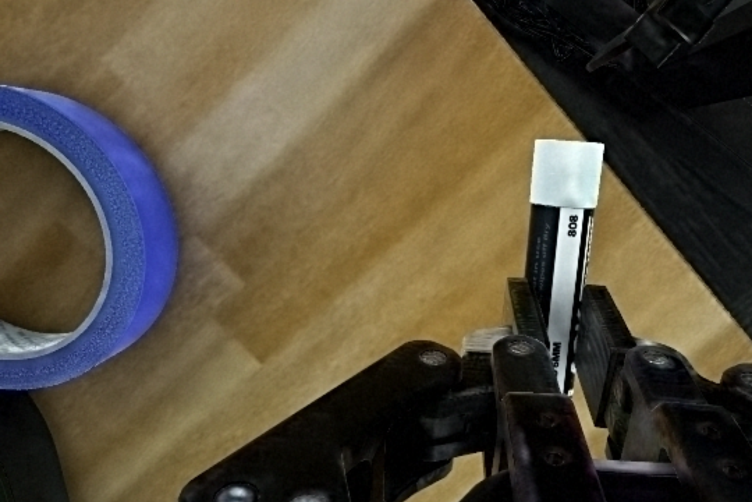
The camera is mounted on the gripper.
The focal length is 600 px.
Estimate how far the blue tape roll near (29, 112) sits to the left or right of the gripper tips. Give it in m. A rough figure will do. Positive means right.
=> -0.16
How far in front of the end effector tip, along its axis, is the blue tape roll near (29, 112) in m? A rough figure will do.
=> 0.04
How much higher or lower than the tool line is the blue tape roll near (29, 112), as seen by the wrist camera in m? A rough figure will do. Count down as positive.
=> -0.05
